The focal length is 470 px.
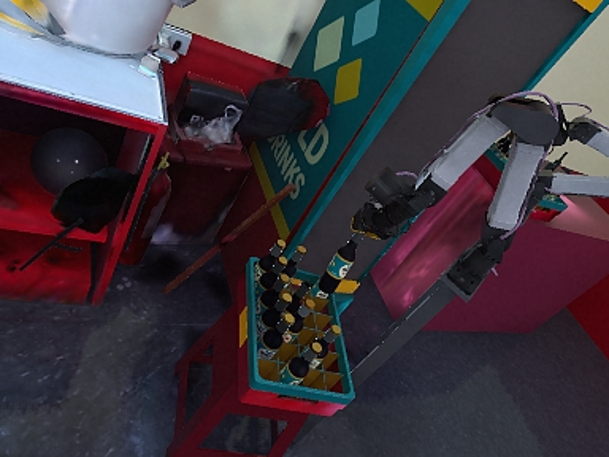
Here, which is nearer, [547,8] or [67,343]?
[547,8]

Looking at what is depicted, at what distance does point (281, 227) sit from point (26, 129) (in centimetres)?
92.3

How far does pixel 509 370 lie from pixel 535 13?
196.8 cm

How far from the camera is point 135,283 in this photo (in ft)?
5.880

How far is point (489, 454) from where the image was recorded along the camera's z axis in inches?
81.51

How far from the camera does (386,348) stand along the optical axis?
1308 mm

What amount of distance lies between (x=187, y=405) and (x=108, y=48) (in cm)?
112.8

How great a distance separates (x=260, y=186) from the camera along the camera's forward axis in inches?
73.36

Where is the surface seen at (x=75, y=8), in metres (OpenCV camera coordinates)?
(-0.575, -0.551, 1.157)

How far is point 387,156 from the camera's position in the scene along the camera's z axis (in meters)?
1.474

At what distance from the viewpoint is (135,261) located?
1835 millimetres

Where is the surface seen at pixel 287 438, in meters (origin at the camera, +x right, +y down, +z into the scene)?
(-0.051, 0.627, 1.396)

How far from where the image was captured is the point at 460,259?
1129mm

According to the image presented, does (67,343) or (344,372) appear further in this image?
(67,343)

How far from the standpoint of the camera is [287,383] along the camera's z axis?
1108mm

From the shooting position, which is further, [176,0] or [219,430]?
[219,430]

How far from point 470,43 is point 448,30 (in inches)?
4.20
